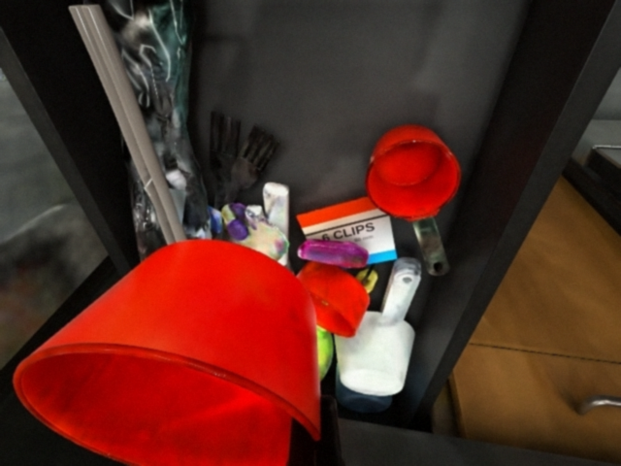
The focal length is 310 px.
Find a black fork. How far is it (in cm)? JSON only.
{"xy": [224, 159], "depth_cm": 24.7}
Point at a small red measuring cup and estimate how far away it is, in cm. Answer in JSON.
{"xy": [418, 167], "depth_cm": 22.4}
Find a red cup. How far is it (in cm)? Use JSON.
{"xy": [156, 394], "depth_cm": 13.4}
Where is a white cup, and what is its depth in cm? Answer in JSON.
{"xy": [361, 371], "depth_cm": 28.9}
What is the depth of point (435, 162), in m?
0.22
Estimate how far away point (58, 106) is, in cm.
17.2
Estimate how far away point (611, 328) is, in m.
0.40
